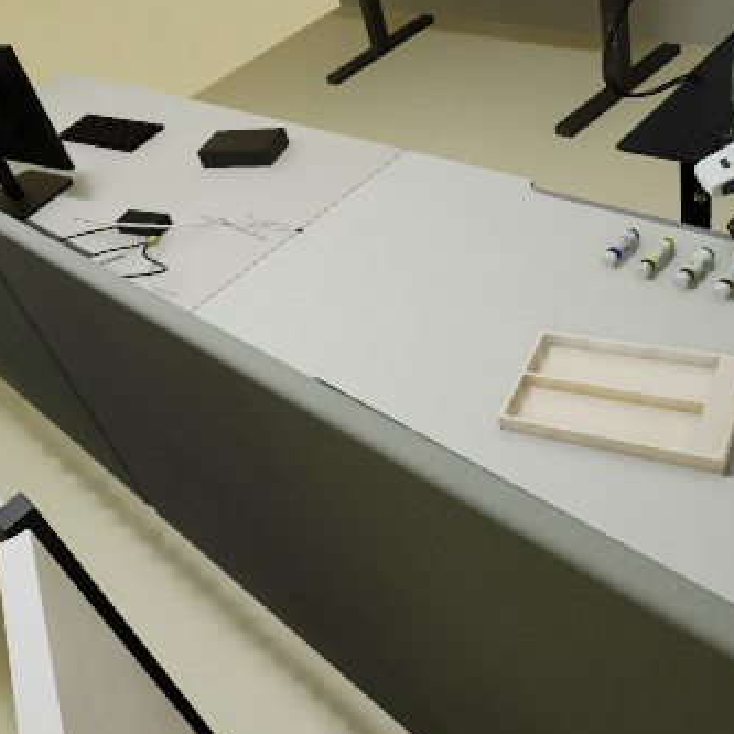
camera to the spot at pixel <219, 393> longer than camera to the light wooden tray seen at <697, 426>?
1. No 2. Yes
1
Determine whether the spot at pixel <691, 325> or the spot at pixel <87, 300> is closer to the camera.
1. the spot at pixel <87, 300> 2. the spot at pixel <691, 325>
1
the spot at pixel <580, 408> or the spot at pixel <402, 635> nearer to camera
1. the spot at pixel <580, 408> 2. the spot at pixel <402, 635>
2
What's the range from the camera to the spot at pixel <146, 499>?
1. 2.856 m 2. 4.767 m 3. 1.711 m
3
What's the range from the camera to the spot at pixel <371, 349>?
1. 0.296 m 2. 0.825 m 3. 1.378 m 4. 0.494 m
3
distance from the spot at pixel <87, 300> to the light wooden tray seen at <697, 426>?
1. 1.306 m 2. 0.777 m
2
